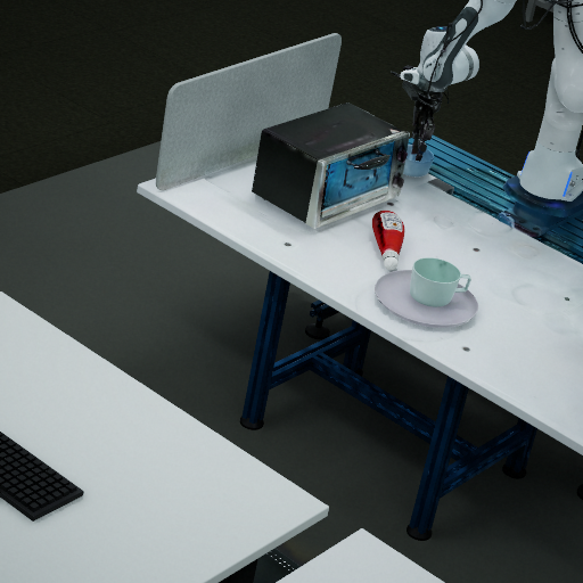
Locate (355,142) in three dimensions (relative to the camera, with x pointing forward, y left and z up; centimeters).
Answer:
(474.8, -17.5, 40.5)

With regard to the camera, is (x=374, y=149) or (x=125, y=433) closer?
(x=125, y=433)

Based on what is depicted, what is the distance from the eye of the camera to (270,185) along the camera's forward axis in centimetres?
475.8

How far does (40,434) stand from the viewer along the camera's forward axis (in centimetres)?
345.6

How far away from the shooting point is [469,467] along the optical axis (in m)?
4.615

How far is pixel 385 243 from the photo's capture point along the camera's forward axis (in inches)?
182.21

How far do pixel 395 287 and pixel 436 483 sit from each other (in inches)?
20.30

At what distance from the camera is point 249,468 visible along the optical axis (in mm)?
3477

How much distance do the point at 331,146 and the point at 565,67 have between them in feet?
2.181

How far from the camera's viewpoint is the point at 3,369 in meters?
3.629

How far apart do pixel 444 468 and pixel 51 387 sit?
128.0cm

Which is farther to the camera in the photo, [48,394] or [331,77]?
[331,77]

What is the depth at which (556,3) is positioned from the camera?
4.658 meters

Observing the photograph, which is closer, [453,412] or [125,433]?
[125,433]

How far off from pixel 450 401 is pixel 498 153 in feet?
8.382

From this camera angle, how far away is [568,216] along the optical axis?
5027 mm

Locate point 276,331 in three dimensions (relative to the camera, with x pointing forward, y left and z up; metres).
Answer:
(4.751, 0.042, -0.110)

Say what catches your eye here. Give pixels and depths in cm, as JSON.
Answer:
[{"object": "pale lilac plate", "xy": [392, 286], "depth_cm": 451.4}, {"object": "red ketchup bottle", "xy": [391, 244], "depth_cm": 462.2}, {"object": "green cup", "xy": [444, 278], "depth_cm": 452.4}]
